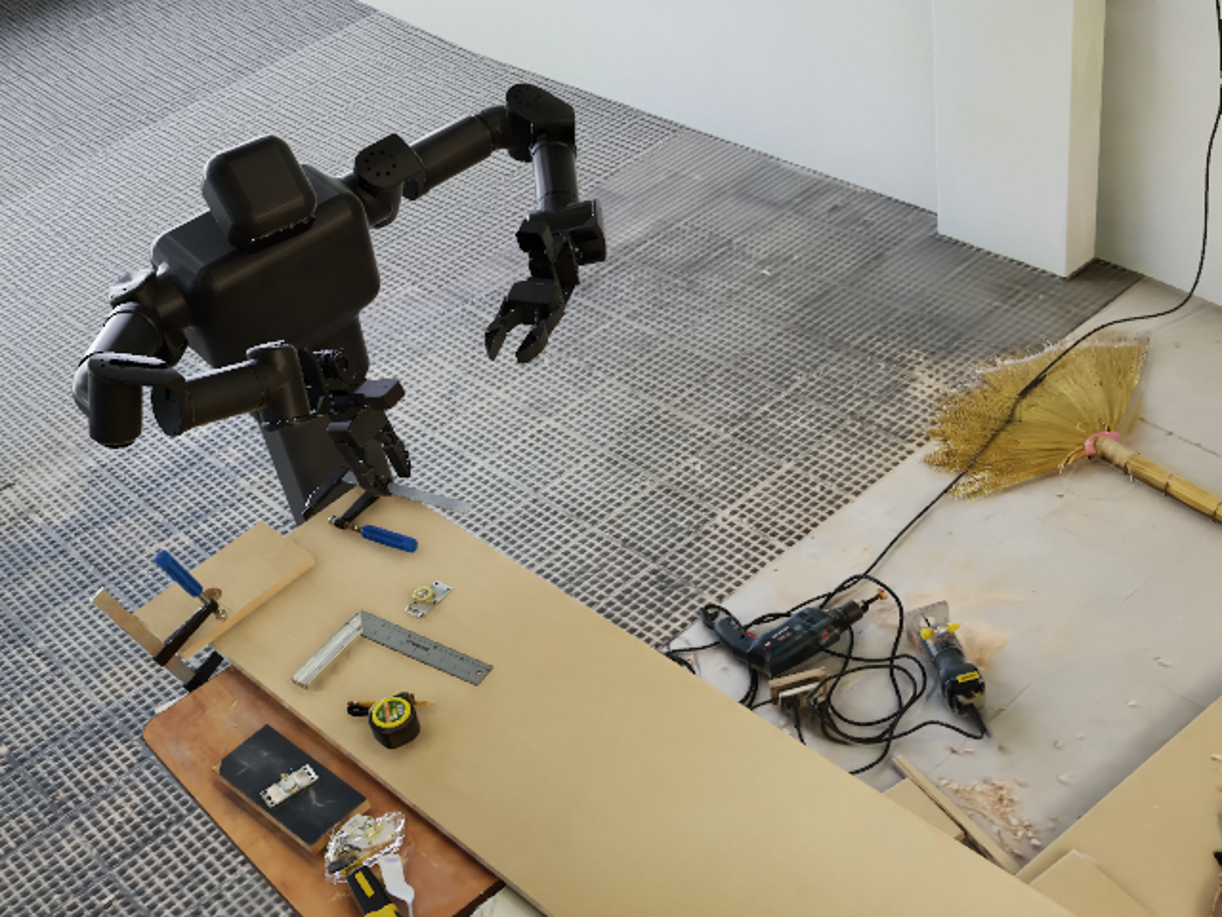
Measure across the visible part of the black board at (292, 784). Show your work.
True size ≈ 10.9 cm
Edges: (267, 817), (314, 758)
Apparent size = √((314 − 267)² + (817 − 758)²) = 75 px
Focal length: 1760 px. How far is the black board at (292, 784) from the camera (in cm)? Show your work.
Depth = focal length × true size ÷ apparent size = 1760 × 10.9 ÷ 75 = 255.8 cm
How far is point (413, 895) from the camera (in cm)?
226.3
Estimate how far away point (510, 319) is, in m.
2.805
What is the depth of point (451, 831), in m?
2.333
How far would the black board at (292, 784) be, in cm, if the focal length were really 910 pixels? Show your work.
Depth = focal length × true size ÷ apparent size = 910 × 10.9 ÷ 75 = 132.3 cm
